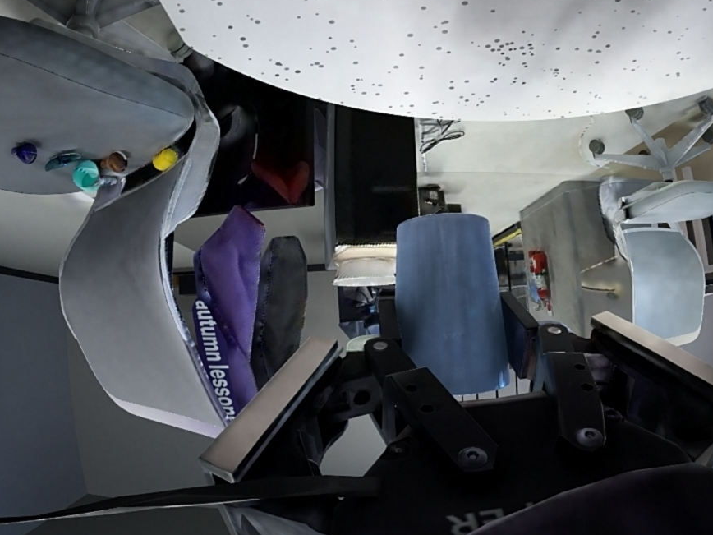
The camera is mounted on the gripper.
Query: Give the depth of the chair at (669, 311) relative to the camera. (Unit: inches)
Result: About 55.6 inches
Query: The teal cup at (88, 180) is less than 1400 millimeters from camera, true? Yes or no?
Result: Yes
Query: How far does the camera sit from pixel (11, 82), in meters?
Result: About 0.320 meters
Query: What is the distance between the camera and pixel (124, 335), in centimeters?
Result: About 65.7 centimeters
